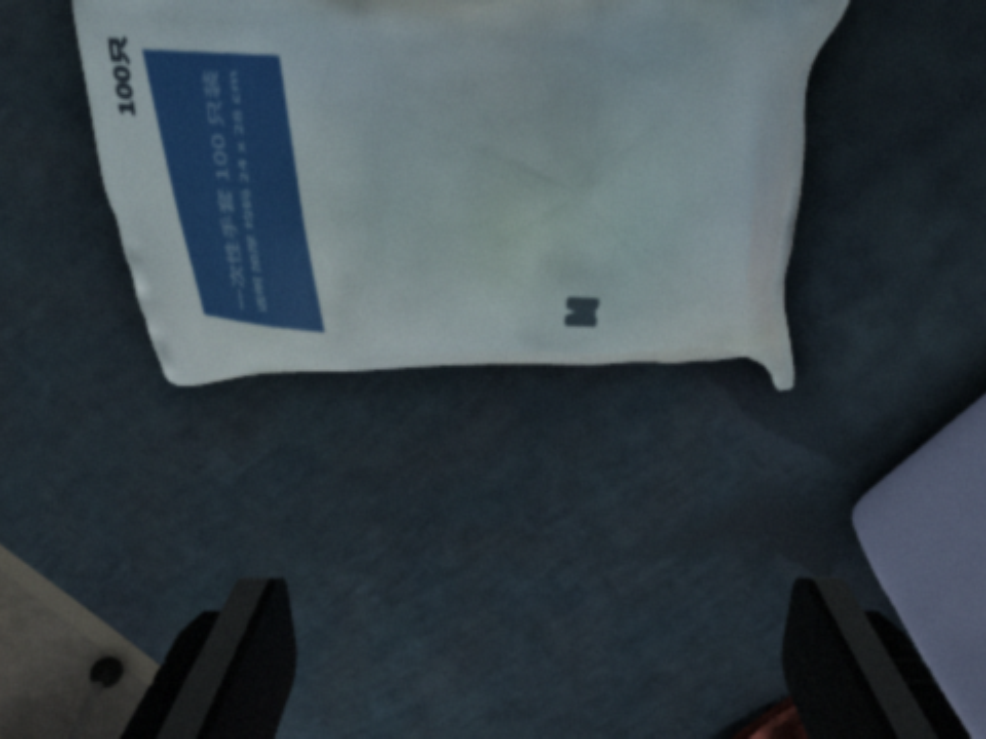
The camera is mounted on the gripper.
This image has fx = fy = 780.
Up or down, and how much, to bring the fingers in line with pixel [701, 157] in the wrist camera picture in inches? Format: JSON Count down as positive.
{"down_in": -2.6}
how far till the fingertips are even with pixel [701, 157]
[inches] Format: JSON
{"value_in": 2.8}
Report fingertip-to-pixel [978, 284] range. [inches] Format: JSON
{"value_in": 6.3}
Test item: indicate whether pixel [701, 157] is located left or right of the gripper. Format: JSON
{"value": "right"}
